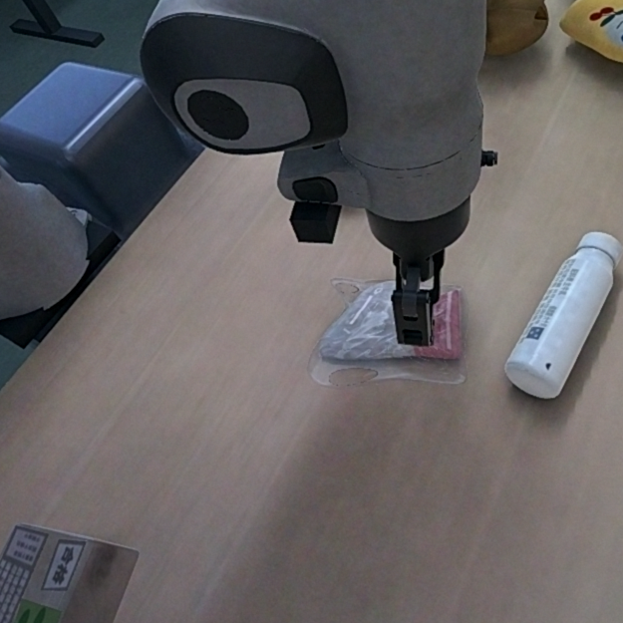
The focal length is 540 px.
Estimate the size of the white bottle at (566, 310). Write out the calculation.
Physical span ≈ 15.4 cm
Edge pixels: (526, 391), (597, 249)
Span in the image = sqrt((597 - 526)^2 + (391 - 249)^2) = 159 px
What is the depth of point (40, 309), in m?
0.62
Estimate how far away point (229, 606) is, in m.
0.43
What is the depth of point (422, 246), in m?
0.37
